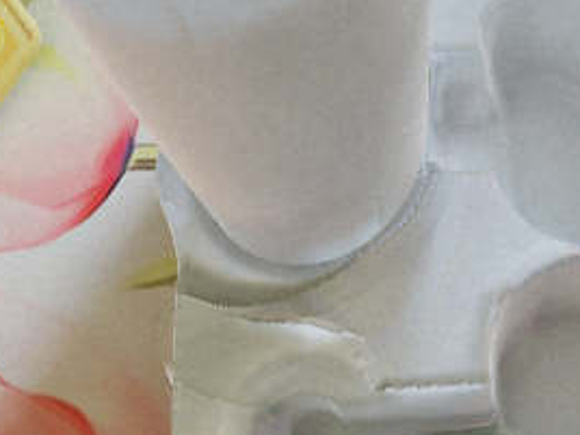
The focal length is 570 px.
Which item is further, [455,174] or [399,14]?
[455,174]

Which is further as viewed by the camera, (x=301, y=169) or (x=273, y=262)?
(x=273, y=262)

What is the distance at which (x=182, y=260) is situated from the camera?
193mm

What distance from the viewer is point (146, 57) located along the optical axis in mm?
103

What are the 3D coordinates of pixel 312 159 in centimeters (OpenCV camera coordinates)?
(0.5, -1.4, 13.4)

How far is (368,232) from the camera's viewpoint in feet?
0.592

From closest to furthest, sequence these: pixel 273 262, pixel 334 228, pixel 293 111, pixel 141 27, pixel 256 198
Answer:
pixel 141 27, pixel 293 111, pixel 256 198, pixel 334 228, pixel 273 262

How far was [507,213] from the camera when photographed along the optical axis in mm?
175

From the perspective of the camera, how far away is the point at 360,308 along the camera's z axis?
0.564 ft

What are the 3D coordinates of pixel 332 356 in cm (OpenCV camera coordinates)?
(1.2, 4.1, 16.8)

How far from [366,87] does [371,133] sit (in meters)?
0.016

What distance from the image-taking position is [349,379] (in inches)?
6.60

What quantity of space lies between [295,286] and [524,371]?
89 millimetres

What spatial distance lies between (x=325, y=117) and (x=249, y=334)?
8.1 cm

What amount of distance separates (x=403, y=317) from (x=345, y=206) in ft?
0.129

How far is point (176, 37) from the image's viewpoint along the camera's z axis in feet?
0.318

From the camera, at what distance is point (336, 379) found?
0.554 ft
